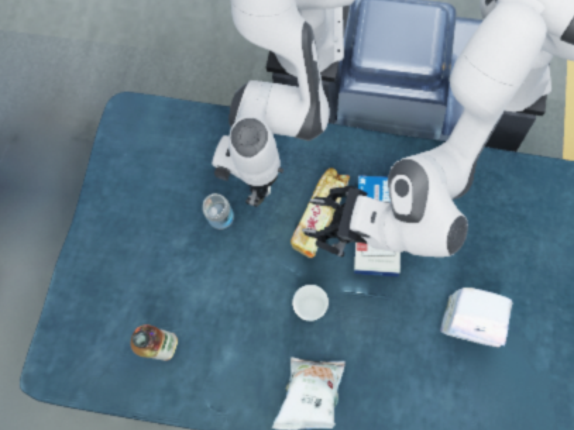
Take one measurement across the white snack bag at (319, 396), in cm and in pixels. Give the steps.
Real size ≈ 11.4 cm
Edge pixels: (286, 390), (338, 400)
Apparent size = √((338 − 286)² + (400 − 390)²) = 53 px
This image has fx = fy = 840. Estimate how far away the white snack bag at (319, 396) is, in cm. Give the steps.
Distance = focal length × real size ÷ apparent size = 840 × 11.4 ÷ 53 = 180.7 cm
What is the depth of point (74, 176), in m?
2.745
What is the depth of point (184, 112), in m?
2.021
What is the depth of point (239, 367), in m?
1.805
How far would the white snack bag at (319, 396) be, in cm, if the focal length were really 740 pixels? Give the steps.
Distance = focal length × real size ÷ apparent size = 740 × 11.4 ÷ 53 = 159.2 cm
